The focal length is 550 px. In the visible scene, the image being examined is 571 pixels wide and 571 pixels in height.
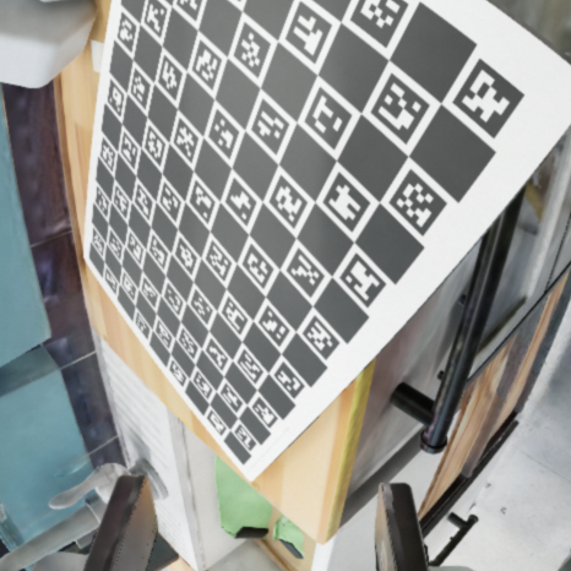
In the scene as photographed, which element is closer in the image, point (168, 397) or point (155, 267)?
point (155, 267)

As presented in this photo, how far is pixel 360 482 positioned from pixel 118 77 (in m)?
0.28

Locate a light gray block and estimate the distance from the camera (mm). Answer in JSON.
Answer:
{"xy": [44, 6], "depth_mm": 243}

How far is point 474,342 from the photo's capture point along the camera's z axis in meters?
0.25

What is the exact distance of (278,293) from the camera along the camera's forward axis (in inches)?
8.91

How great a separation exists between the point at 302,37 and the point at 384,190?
55mm

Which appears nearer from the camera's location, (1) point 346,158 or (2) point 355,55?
(2) point 355,55

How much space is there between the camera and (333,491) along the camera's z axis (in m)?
0.28

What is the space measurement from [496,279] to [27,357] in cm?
37.9

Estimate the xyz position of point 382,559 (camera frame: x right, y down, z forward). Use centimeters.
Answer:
(2.2, 6.6, 11.9)

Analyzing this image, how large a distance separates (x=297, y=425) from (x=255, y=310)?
0.06m

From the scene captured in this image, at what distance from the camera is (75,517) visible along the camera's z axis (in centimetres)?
47.5

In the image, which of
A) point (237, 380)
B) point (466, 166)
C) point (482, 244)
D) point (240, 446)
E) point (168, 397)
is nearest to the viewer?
point (466, 166)

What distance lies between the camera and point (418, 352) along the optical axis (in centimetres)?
30.3

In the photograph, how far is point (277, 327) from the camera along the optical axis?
237mm

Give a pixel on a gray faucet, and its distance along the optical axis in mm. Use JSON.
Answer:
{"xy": [0, 569], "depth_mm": 419}

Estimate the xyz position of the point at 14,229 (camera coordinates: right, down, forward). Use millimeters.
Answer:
(-186, -34, 344)

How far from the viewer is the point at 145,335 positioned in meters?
0.36

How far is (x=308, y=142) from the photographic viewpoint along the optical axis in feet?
0.59
